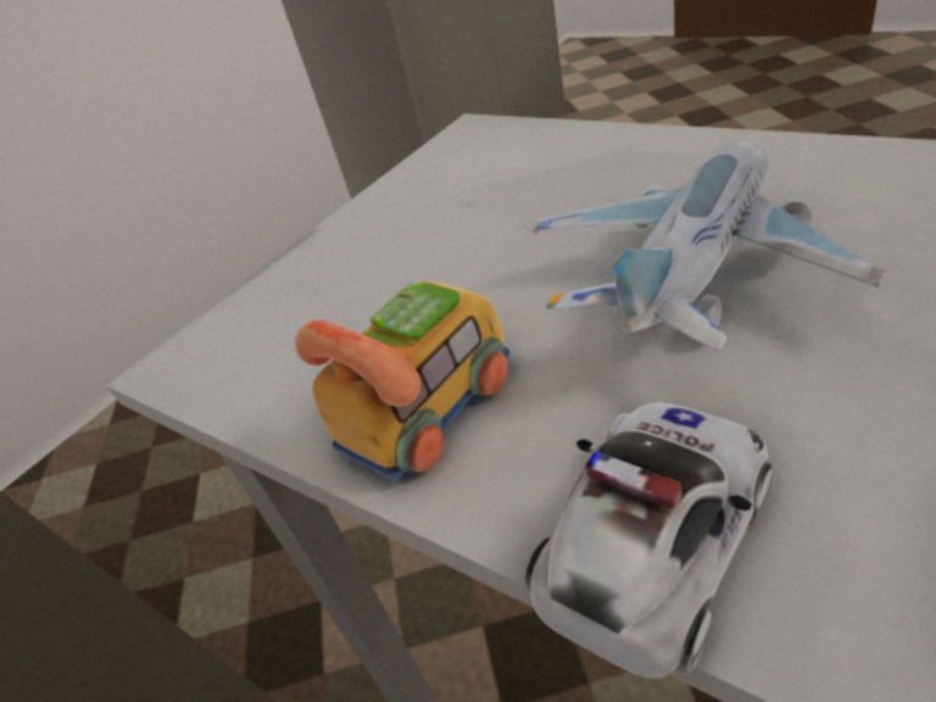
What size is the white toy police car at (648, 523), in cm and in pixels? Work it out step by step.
True size ≈ 12.4 cm
Endpoints: (593, 653), (697, 410)
Size in pixels = √((697 − 593)² + (653 − 410)²) = 264 px
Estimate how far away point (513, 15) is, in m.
2.351
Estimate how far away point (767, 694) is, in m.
0.263
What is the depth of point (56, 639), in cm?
138.0
